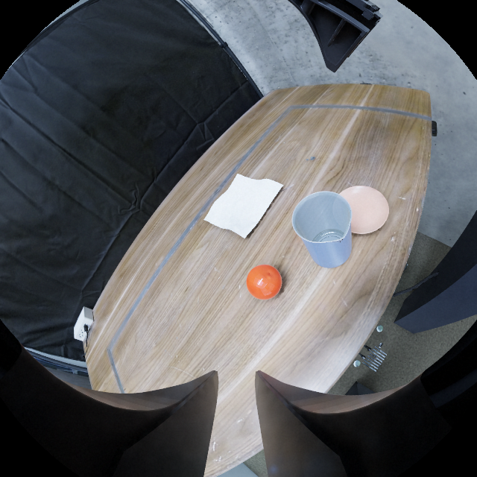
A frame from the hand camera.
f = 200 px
* **EE vertical move in image to aim at the translucent blue measuring cup:** Up
* **tip-to-spot at (150, 381) offset:** Left: 19cm, down: 29cm and forward: 18cm
* **tool-frame planar fingertip move to the white napkin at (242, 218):** Right: 1cm and up: 4cm
* **TCP lateral offset to the orange-red ball:** Right: 4cm
* **the translucent blue measuring cup lateral position vs fingertips:** Right: 12cm
* **measured fingertip distance to the spot at (202, 323):** 28cm
* **Image up/down needed from the gripper's centerline for the spot at (332, 60):** Up
